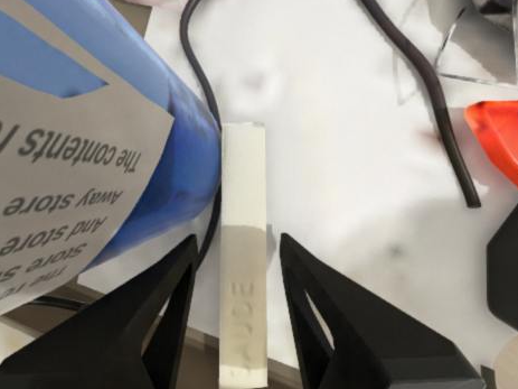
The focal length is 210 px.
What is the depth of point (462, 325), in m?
0.11
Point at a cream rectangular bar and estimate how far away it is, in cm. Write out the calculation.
Pixel: (238, 207)
Endpoints: (220, 255), (265, 255)
Size in pixels = 265 - 220 = 45 px
True size ≈ 2.4 cm
Depth = focal length × true size / size in pixels = 210 × 2.4 / 45 = 11.2 cm
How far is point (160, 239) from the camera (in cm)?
13.6
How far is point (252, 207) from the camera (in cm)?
10.8
